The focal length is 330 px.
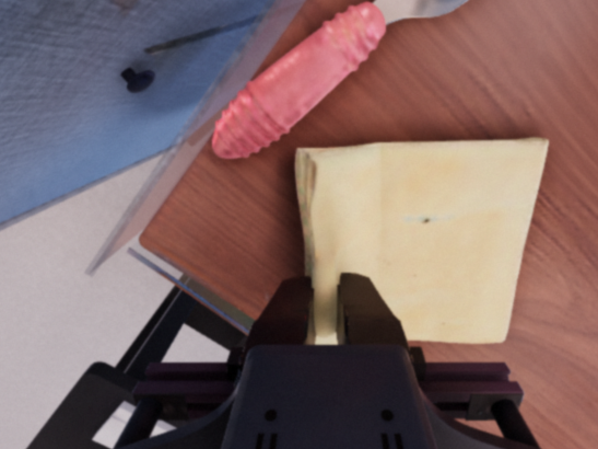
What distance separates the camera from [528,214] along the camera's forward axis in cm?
14.0

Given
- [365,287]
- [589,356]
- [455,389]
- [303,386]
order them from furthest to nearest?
[589,356] → [365,287] → [455,389] → [303,386]

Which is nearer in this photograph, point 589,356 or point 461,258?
point 461,258

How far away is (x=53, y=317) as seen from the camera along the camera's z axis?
115.9 cm

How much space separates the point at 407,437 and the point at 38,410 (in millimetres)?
1753

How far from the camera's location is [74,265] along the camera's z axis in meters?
1.07

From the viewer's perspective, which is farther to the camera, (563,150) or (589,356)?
(589,356)

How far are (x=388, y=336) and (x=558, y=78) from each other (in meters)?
0.12

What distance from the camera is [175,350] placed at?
118.2cm

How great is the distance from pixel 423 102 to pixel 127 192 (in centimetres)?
97.1

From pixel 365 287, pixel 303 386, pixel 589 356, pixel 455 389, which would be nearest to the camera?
pixel 303 386

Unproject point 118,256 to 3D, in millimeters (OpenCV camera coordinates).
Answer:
(-528, 92, 1044)

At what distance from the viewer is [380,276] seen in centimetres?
15.5

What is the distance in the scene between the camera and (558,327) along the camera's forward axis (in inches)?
6.81

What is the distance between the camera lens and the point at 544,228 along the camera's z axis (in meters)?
0.15

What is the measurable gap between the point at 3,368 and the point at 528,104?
5.529ft

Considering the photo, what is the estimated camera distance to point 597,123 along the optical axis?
13.0 centimetres

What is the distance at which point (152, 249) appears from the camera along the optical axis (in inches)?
6.80

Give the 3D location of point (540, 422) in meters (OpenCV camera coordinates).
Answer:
(0.152, 0.123, 0.202)

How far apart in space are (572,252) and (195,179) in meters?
0.18

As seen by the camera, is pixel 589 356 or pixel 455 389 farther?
pixel 589 356

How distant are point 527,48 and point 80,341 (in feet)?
4.65

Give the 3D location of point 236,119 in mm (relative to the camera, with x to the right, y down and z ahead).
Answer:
(-23, -40, 129)
